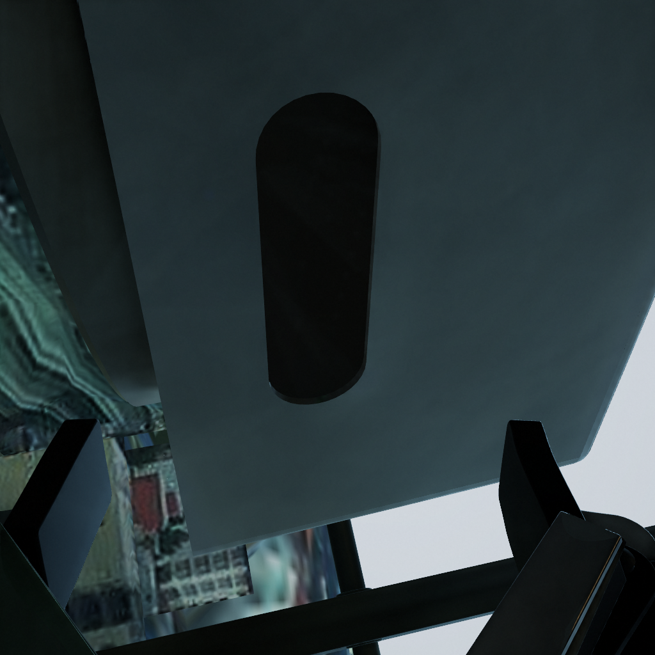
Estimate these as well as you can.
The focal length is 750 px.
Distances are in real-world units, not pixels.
What distance separates pixel (x=570, y=91) from pixel (x=56, y=70)? Reply in plain English.
=> I'd say 12 centimeters.
What distance separates pixel (x=245, y=57) from pixel (x=71, y=183)? Reply in plain English.
=> I'd say 6 centimeters.
What distance separates pixel (x=137, y=107) from pixel (x=91, y=122)? Reply in plain English.
=> I'd say 2 centimeters.
Guess how far pixel (x=570, y=91) is from the lens. Reply in plain English.
=> I'd estimate 18 centimeters.
depth of pixel (x=642, y=293)
Reply in plain English.
=> Close to 24 centimeters.
Depth to pixel (x=56, y=70), please. Reply in plain English.
=> Its depth is about 15 centimeters.
